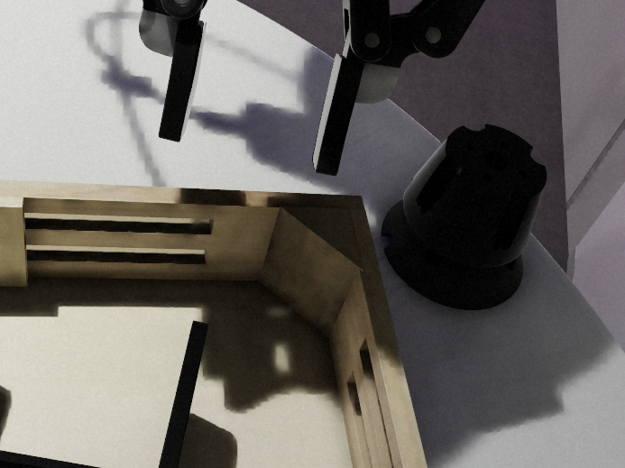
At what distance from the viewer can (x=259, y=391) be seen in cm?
34.1

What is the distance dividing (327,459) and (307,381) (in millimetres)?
35

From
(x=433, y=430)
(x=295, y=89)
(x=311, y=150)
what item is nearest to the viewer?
(x=433, y=430)

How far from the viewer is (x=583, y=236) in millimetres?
1929

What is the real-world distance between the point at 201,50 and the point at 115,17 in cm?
22.5

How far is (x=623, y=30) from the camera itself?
204.6 cm

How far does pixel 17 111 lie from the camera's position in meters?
0.412

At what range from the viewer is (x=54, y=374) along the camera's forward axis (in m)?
0.325

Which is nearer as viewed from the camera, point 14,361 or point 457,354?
point 14,361

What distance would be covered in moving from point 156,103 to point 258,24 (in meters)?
0.098

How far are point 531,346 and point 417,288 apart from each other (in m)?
0.059

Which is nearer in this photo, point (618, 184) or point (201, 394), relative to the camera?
point (201, 394)

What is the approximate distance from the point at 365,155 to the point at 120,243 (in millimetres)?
158

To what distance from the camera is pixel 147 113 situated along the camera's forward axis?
0.432 metres

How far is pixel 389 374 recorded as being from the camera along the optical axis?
11.79 inches

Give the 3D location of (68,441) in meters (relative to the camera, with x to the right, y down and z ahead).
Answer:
(-0.091, 0.077, 0.309)

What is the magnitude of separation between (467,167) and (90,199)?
0.524 feet

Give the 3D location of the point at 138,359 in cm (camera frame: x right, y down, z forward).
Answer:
(-7.1, 5.1, 33.8)

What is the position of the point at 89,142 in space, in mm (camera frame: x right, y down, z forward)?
(-109, -45, 410)

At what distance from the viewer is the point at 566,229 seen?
2.040 m

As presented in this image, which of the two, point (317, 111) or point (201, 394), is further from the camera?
point (317, 111)

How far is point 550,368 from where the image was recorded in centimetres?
38.5

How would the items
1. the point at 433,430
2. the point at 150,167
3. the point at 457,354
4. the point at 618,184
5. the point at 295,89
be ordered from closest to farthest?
1. the point at 433,430
2. the point at 457,354
3. the point at 150,167
4. the point at 295,89
5. the point at 618,184
